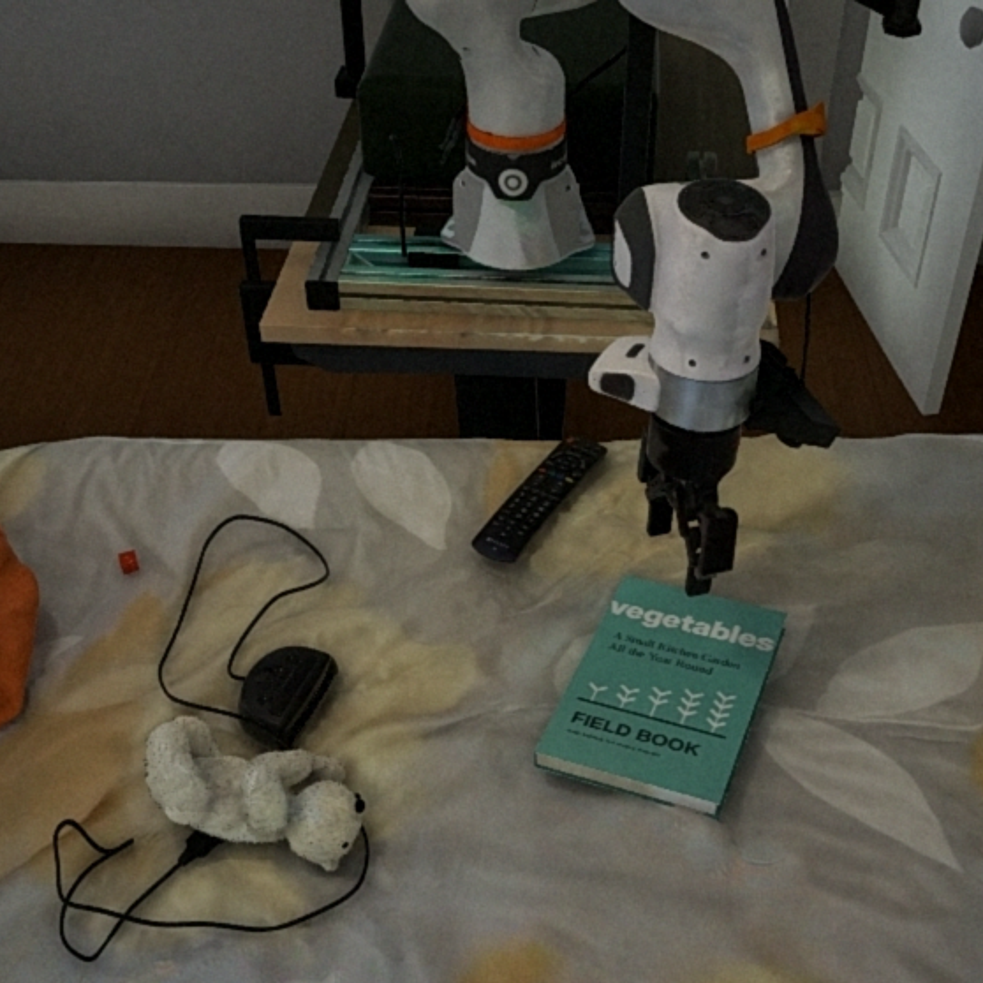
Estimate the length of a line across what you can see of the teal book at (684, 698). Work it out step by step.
Actual size: about 16.3 cm
Endpoints: (579, 661), (752, 722)
Size in pixels = sqrt((752 - 579)^2 + (722 - 661)^2) = 183 px
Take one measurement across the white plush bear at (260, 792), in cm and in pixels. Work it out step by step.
Actual size: about 18.0 cm
Endpoints: (146, 758), (362, 823)
Size in pixels = sqrt((362 - 146)^2 + (823 - 758)^2) = 226 px
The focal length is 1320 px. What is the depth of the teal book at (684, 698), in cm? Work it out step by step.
Distance from the camera = focal length * actual size / size in pixels = 1320 * 16.3 / 183 = 117.6 cm
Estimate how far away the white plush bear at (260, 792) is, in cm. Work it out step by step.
Distance from the camera = focal length * actual size / size in pixels = 1320 * 18.0 / 226 = 105.1 cm
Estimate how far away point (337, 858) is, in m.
1.07
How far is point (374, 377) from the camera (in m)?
2.70
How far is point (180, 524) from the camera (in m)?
1.36
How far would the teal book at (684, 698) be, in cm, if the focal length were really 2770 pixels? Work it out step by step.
Distance from the camera = focal length * actual size / size in pixels = 2770 * 16.3 / 183 = 246.7 cm
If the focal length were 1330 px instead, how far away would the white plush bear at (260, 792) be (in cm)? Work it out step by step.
Distance from the camera = focal length * actual size / size in pixels = 1330 * 18.0 / 226 = 105.9 cm
